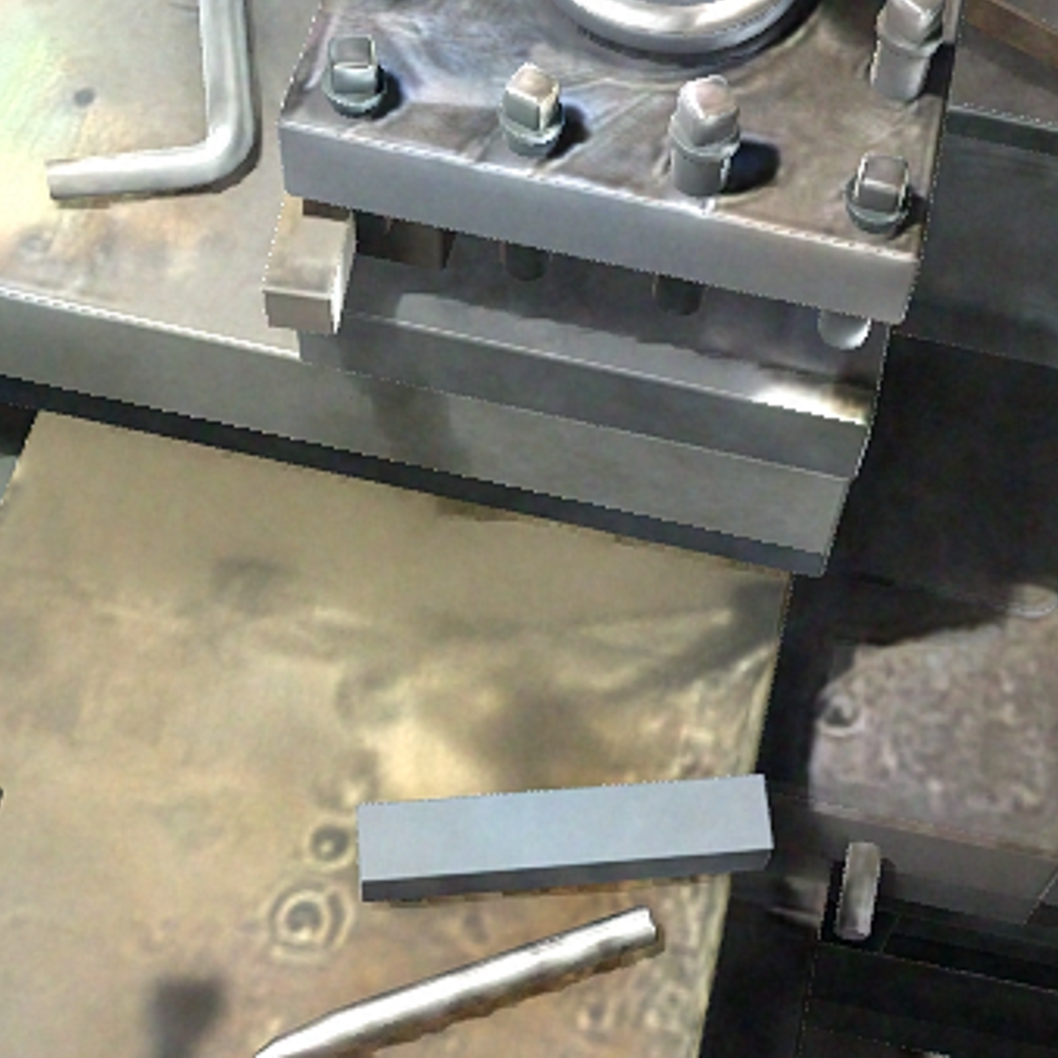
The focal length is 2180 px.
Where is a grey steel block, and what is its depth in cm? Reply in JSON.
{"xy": [588, 841], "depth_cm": 53.9}
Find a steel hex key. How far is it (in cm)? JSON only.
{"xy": [160, 176], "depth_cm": 55.4}
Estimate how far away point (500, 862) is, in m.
0.533
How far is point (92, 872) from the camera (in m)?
0.539
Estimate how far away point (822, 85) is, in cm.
48.3
